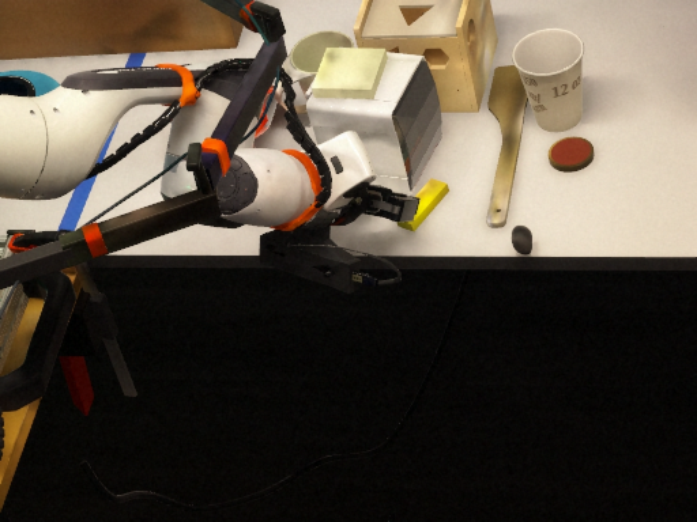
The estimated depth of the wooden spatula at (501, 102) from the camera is 9.8 feet.
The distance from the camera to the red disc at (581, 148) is 9.5 feet.
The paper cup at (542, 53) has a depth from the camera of 9.6 feet.
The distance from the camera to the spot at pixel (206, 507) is 10.3 feet.
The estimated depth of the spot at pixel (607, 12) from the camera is 10.1 feet.
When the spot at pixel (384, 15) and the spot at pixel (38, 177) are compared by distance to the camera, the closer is the spot at pixel (38, 177).
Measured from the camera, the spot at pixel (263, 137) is 10.0 feet away.
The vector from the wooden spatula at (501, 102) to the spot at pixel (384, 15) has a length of 0.6 feet.
